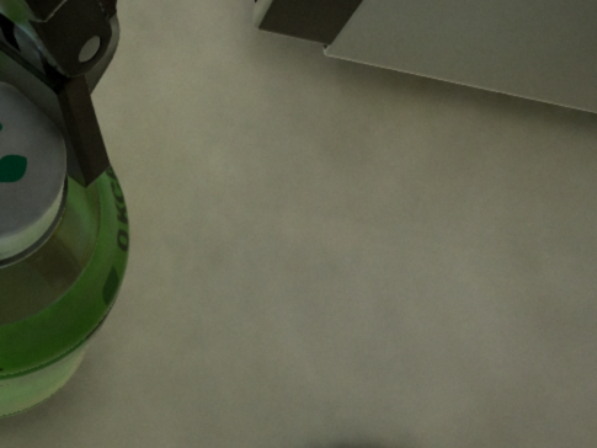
<question>How far does the spot at pixel x=0, y=211 lie from the point of view of this shot?</question>
<answer>Approximately 0.210 m</answer>
<question>Depth to the spot at pixel x=344, y=187, please.</question>
<answer>Approximately 0.458 m</answer>
<question>So how far away from us is the spot at pixel x=547, y=425 in this picture?</question>
<answer>Approximately 0.456 m</answer>
